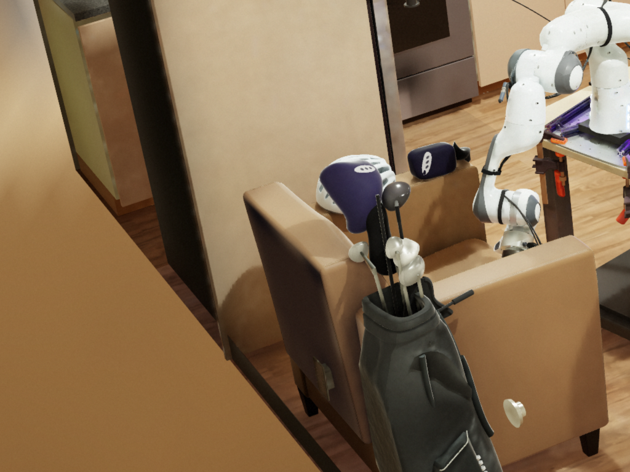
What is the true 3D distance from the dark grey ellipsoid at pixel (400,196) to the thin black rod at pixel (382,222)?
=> About 0.3 feet.
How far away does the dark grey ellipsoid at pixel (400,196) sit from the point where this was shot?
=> About 12.9 feet.
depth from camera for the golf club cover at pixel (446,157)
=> About 15.3 feet.
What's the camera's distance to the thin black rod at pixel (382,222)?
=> About 12.8 feet.
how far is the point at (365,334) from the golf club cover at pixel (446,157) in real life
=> About 3.0 feet.
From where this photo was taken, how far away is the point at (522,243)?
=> About 14.2 feet.
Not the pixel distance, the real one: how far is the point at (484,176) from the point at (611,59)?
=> About 1.8 feet.
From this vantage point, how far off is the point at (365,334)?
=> About 12.9 feet.
